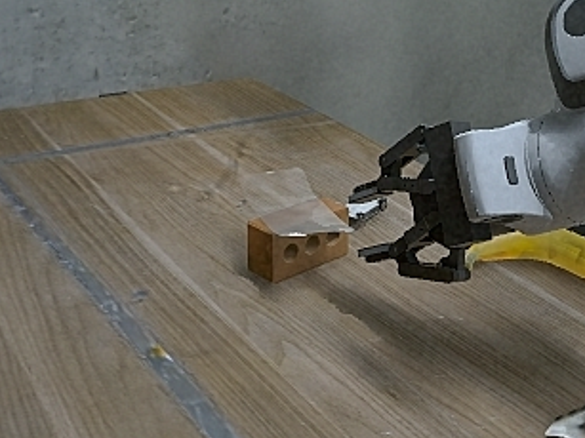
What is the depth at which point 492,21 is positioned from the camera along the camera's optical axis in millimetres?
1850

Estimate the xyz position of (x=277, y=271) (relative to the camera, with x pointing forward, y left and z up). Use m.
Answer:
(0.918, 0.014, -0.049)

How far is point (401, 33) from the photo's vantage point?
1.75 metres

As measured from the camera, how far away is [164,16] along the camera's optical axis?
1518 mm

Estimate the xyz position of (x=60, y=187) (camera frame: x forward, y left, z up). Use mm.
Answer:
(1155, 273, 38)

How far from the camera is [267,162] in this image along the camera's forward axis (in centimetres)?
123.3

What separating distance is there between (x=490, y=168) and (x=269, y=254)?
29.7 cm

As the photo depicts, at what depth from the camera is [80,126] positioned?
4.484ft

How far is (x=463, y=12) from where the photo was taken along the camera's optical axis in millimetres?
1807

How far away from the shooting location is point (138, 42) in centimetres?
151.2

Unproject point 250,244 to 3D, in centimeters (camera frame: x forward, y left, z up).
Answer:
(93.1, 4.0, -2.4)

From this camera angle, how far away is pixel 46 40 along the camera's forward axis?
1.44m

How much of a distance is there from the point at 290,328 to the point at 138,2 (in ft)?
2.64

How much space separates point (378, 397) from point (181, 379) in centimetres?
15.6

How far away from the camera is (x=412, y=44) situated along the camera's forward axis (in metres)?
1.77
